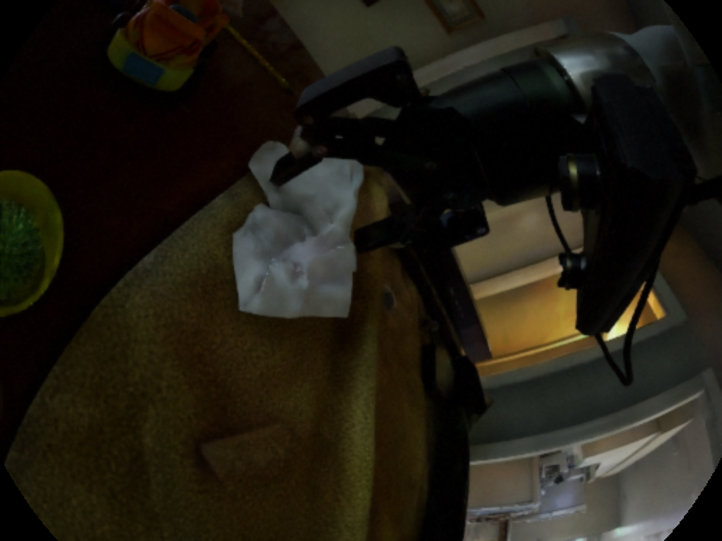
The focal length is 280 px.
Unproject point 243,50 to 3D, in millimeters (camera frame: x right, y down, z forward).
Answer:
(-147, -276, 252)

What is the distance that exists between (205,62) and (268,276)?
0.185 meters

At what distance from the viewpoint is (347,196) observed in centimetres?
21.4

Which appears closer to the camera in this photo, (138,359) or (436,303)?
(138,359)

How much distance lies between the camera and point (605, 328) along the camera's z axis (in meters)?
0.111

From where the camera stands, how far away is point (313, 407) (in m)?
0.181

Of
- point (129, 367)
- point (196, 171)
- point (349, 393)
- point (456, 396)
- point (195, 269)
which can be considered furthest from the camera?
point (456, 396)

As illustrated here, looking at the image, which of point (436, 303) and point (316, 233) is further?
point (436, 303)

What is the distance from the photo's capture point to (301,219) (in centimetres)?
21.2

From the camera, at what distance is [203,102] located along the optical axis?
18.7 cm

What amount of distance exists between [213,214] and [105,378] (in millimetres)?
122

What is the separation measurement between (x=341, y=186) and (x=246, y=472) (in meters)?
0.212

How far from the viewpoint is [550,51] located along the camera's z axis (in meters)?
0.080

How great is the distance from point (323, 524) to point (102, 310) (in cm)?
19.3

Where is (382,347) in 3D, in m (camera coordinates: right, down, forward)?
(0.024, 0.084, 0.297)

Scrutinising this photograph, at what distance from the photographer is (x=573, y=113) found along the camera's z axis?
8.3 cm

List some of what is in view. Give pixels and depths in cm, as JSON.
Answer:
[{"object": "yellow pencil", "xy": [250, 50], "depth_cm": 25.8}, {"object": "orange toy car", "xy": [168, 40], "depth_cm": 10.8}]

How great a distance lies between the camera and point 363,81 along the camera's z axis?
0.329 ft
